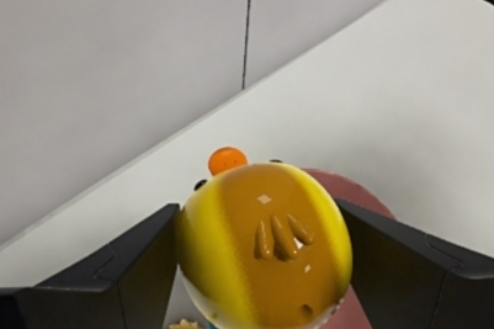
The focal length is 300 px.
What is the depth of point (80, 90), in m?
0.231
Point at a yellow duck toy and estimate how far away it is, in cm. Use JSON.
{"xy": [237, 245], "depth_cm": 6.9}
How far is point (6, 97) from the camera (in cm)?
19.9
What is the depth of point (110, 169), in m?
0.327
